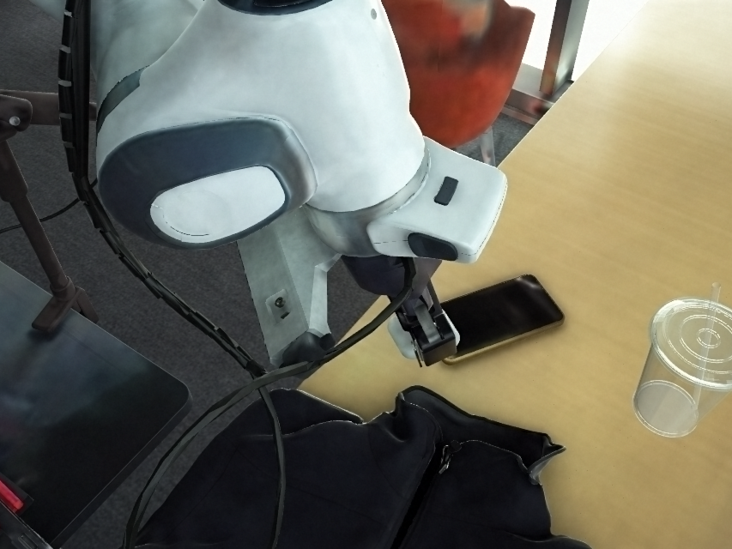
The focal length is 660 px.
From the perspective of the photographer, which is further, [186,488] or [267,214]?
[186,488]

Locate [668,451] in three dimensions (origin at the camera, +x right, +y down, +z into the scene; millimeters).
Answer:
(290, 170, 623)

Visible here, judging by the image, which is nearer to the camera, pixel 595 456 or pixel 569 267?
pixel 595 456

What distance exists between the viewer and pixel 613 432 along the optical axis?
638mm

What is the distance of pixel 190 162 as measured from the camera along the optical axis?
32.5cm

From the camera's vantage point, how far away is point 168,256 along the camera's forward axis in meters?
1.768

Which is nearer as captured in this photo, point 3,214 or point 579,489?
point 579,489

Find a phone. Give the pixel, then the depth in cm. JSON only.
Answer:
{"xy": [480, 329], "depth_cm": 71.2}

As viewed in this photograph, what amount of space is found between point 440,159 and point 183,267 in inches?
56.19

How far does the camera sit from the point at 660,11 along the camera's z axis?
3.844 ft

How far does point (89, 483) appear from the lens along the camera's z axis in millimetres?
578

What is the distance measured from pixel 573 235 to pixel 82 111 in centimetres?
59.9

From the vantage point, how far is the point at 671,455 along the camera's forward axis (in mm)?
620

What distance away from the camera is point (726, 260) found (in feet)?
2.555

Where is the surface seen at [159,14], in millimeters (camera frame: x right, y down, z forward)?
(-118, -149, 384)

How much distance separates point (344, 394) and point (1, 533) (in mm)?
316

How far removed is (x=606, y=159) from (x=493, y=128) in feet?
4.025

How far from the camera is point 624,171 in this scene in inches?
35.05
